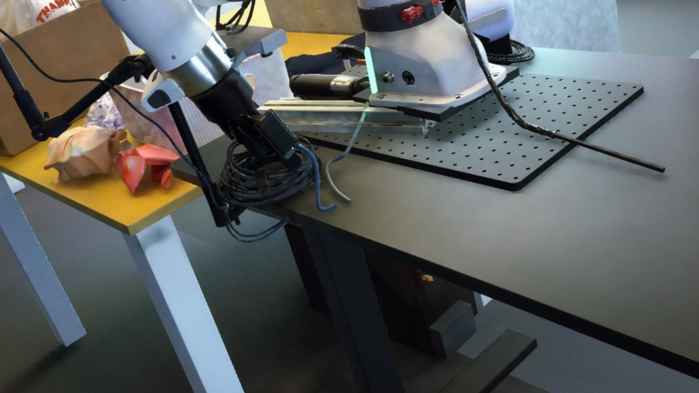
Checking: how far is the black cable coil at x=260, y=189 from my camera right now? Reply in plain English.
Somewhere near 1.07 m.

is the surface at x=463, y=295 more distant from the lens than the cream clothing at x=76, y=150
Reply YES or NO.
YES

Depth of the pinkish red cloth at x=127, y=163 from the viewer? Reply in plain English.
Close to 1.50 m.

If you stretched a string from the pinkish red cloth at x=127, y=163 straight to the black cable coil at x=260, y=189, how long would it be? Reply in plain English.
Close to 0.53 m.

